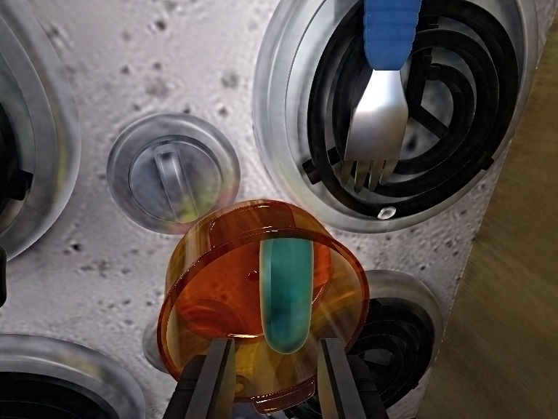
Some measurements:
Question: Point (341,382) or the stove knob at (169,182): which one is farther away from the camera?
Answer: the stove knob at (169,182)

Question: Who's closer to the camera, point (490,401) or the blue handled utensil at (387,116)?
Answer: the blue handled utensil at (387,116)

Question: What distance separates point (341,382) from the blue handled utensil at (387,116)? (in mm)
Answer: 93 millimeters

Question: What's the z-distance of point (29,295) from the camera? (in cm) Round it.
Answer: 15 centimeters

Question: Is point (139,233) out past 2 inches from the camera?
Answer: yes

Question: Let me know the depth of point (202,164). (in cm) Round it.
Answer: 13 centimeters

